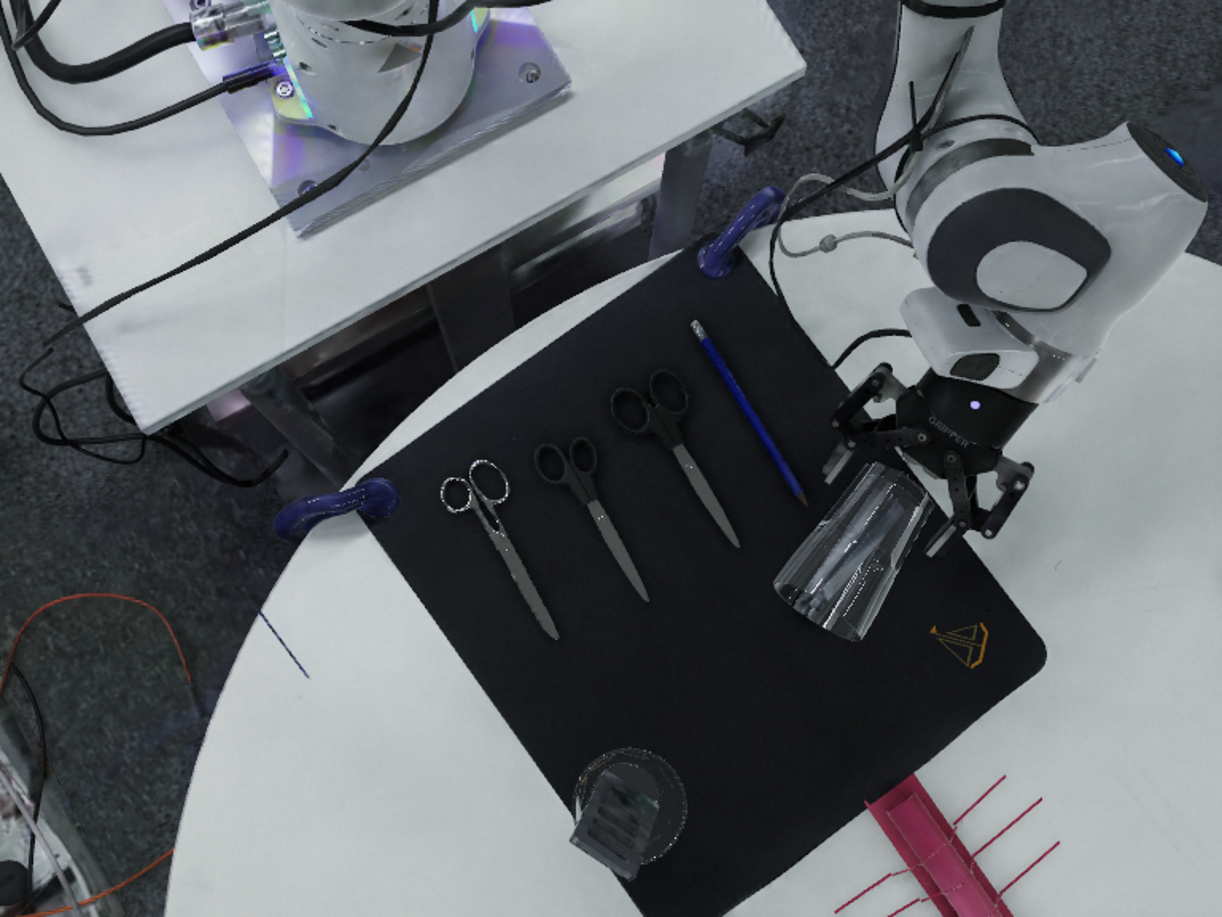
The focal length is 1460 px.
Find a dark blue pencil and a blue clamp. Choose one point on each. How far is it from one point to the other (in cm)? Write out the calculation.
Dark blue pencil: pixel (786, 475), depth ≈ 114.4 cm
Blue clamp: pixel (299, 515), depth ≈ 111.3 cm
Offset across the image ≈ 37.5 cm
Depth offset = 114.4 − 111.3 = 3.1 cm
Distance = √(offset across the image² + depth offset²) = √(37.5² + 3.1²) = 37.6 cm
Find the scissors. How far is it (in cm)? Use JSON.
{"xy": [661, 421], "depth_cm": 115.3}
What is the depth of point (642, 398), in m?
1.152
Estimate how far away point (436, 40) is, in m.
1.060
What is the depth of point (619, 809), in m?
1.036
